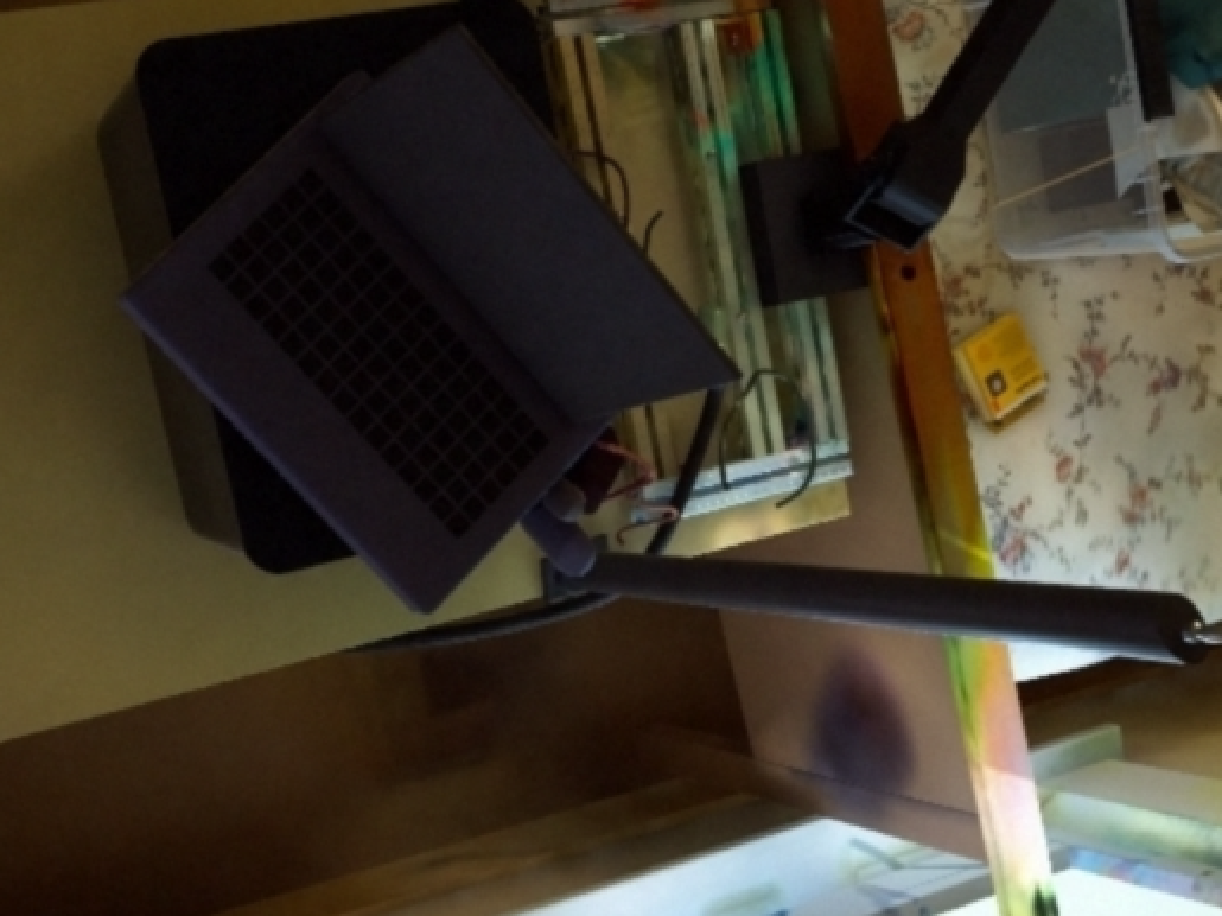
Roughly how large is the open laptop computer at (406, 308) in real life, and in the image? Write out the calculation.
Real size ≈ 35.5 cm
Opposite edges: (275, 144), (550, 487)
Size in pixels = √((550 − 275)² + (487 − 144)²) = 440 px
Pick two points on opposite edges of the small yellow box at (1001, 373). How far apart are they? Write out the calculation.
Real size ≈ 8.5 cm
Opposite edges: (968, 388), (1036, 359)
Size in pixels = √((1036 − 968)² + (388 − 359)²) = 74 px
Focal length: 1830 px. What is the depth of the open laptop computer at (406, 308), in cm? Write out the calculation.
Distance from the camera = focal length × real size ÷ size in pixels = 1830 × 35.5 ÷ 440 = 147.6 cm
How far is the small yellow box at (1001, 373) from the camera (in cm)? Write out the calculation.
Distance from the camera = focal length × real size ÷ size in pixels = 1830 × 8.5 ÷ 74 = 210.2 cm
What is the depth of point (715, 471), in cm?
183.8
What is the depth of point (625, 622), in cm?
270.2
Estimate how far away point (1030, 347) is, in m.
1.99
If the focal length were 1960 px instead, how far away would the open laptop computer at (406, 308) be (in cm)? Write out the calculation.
Distance from the camera = focal length × real size ÷ size in pixels = 1960 × 35.5 ÷ 440 = 158.1 cm
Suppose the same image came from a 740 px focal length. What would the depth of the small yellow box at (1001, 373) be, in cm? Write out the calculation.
Distance from the camera = focal length × real size ÷ size in pixels = 740 × 8.5 ÷ 74 = 85.0 cm
